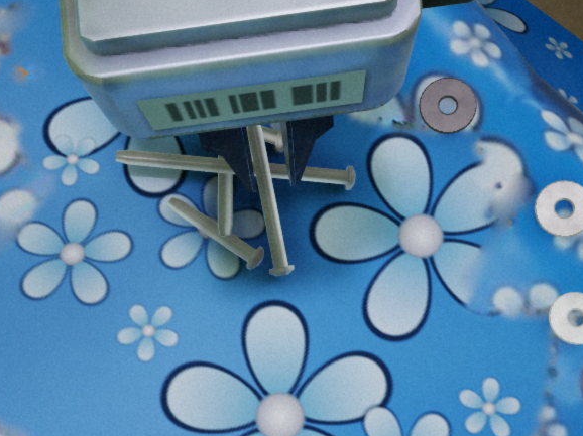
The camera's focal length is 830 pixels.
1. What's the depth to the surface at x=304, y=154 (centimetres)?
The camera is 23.0 cm from the surface at x=304, y=154.
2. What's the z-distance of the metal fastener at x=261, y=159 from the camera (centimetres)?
Roughly 25.8 cm.
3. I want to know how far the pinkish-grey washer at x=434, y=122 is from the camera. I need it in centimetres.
About 27.1 cm from the camera.
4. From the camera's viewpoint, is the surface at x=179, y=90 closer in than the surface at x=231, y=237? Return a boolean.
True
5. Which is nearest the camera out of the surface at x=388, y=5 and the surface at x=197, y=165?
It looks like the surface at x=388, y=5 is nearer.
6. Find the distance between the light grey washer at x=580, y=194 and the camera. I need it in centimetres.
About 26.1 cm.
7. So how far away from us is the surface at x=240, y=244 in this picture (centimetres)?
Looks like 26.0 cm.
